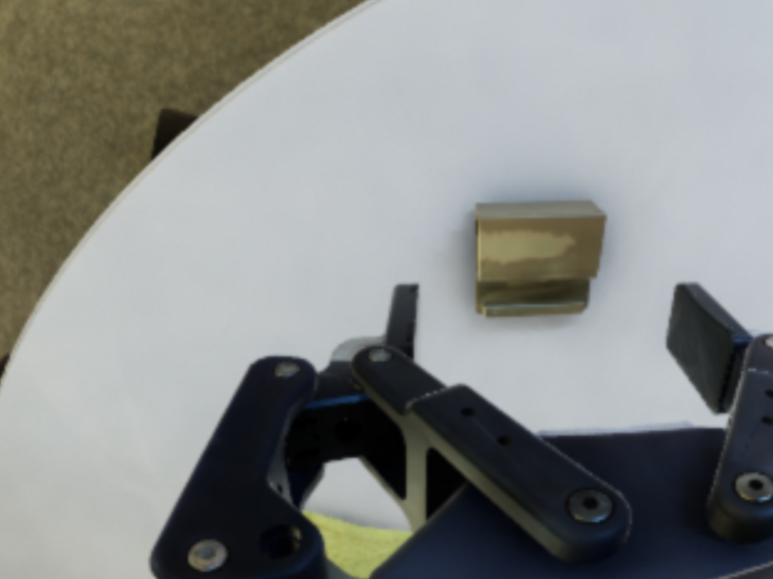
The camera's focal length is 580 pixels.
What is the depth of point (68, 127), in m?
0.932
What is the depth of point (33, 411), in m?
0.244
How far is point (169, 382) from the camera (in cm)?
23.3
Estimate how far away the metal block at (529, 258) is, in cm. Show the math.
Real size ~ 4.3 cm
Edge pixels: (476, 258), (599, 258)
Size in pixels = 599 - 476 = 123 px
Depth = focal length * real size / size in pixels = 580 * 4.3 / 123 = 20.3 cm
